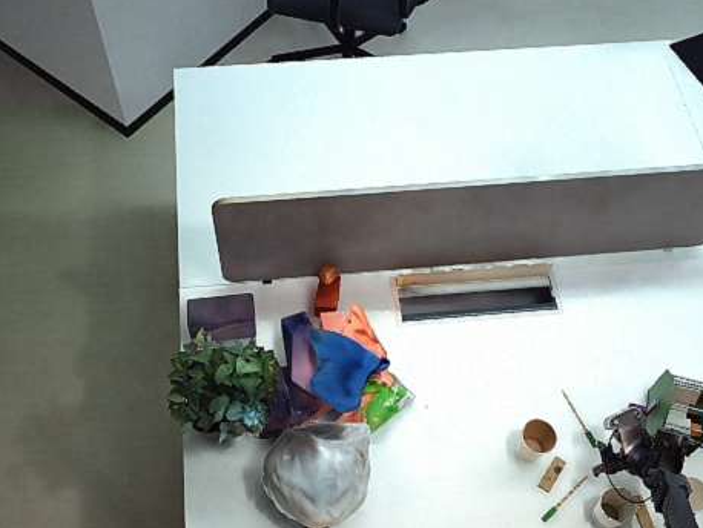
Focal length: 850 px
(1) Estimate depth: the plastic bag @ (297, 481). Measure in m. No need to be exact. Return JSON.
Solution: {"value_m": 1.6}
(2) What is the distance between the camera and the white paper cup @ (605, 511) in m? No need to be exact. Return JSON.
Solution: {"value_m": 1.8}
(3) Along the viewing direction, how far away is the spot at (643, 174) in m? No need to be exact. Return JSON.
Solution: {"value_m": 1.8}
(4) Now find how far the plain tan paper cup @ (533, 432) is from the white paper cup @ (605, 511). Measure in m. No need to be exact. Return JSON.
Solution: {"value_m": 0.2}
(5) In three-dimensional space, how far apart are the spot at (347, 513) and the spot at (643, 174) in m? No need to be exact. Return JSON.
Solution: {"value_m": 0.9}
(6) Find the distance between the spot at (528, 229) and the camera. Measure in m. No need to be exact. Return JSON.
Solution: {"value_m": 1.9}
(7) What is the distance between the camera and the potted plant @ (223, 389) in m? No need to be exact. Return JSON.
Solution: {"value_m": 1.6}
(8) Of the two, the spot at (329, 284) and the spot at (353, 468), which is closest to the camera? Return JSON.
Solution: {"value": "spot at (353, 468)"}
